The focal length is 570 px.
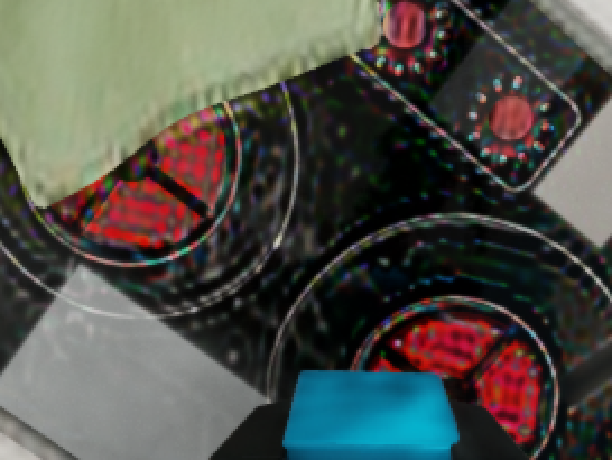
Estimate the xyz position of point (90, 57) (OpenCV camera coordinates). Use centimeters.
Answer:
(-5.3, -4.4, 15.5)

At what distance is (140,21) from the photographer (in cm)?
15.3

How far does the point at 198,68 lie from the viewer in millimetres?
153

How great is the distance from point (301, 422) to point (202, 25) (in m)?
0.103

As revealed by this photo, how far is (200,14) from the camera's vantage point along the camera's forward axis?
151mm

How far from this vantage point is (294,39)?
0.490 feet

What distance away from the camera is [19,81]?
0.520 ft

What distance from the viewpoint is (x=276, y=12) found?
149mm

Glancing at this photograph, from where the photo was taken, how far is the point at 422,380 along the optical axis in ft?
0.374

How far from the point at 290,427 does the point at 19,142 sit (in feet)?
0.365

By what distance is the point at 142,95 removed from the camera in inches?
6.12

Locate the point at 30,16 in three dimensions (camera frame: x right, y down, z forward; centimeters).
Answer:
(-6.8, -5.3, 15.6)

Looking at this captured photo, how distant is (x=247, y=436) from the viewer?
0.097 metres

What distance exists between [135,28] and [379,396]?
0.362 ft

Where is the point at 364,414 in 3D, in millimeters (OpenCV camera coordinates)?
(11, 33, 101)
